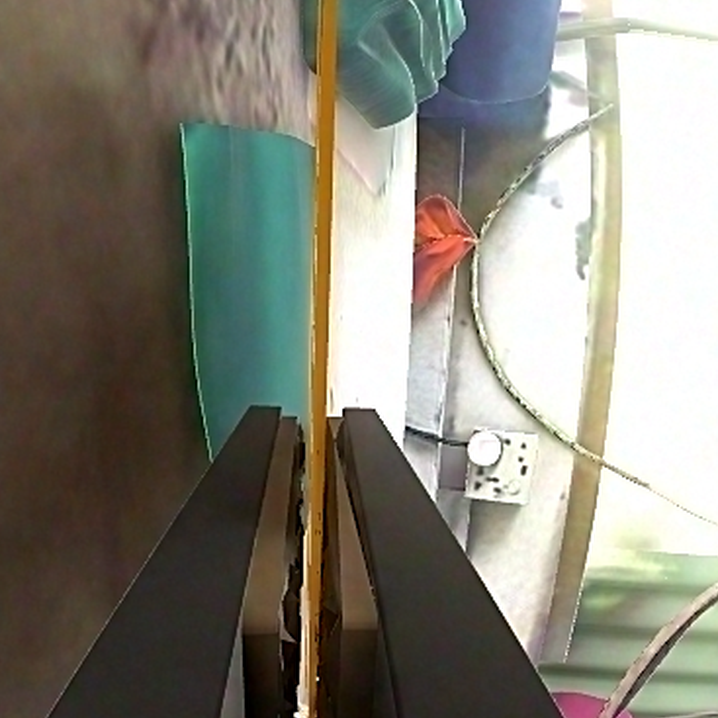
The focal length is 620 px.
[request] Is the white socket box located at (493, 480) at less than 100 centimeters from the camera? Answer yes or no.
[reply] yes
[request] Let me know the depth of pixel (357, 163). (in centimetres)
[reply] approximately 40.5 centimeters
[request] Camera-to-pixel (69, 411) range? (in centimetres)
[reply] approximately 13.5 centimeters
